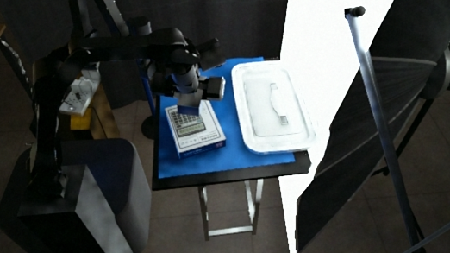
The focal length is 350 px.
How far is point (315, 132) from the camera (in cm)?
104.2
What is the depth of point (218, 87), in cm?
88.4
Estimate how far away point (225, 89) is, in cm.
118.2
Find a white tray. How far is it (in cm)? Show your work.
Position in the image: (267, 113)
Edges: (238, 113), (308, 100)
Size in pixels = √((308 - 238)² + (113 - 100)²) = 71 px
Physical size ≈ 23.7 cm
Depth = focal length × physical size / size in pixels = 350 × 23.7 / 71 = 116.8 cm
